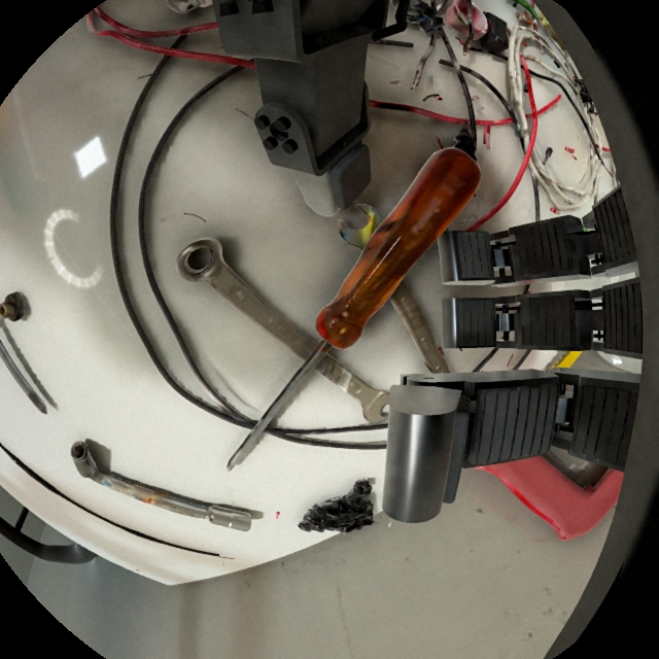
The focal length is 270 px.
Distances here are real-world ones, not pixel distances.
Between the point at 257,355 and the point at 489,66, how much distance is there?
216 mm

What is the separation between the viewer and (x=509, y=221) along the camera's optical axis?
0.131 metres

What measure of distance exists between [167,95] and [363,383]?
0.550ft

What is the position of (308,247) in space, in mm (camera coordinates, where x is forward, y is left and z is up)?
(112, 9, 34)

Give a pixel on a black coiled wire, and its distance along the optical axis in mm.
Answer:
[174,383], 116 mm

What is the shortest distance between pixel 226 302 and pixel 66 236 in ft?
0.287

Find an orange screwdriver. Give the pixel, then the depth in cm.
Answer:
[404,224], 9.6 cm

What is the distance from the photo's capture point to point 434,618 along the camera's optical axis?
0.113 m

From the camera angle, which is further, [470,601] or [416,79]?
[470,601]

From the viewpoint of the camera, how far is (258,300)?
0.111m

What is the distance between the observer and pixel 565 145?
4.68 inches

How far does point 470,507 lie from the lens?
6.96 inches

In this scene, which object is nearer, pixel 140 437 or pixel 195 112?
pixel 195 112

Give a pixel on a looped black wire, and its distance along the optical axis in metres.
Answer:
[159, 150], 0.077 metres

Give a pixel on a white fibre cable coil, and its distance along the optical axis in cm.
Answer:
(515, 85), 8.4 cm

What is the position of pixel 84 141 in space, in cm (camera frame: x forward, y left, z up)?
(6.5, 10.7, 8.2)

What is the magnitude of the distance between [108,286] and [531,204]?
0.240 metres

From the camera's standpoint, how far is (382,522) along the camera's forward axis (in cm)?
20.9

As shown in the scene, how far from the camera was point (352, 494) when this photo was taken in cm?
16.9

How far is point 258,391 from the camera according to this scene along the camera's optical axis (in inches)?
5.20

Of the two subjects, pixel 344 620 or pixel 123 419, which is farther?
pixel 344 620
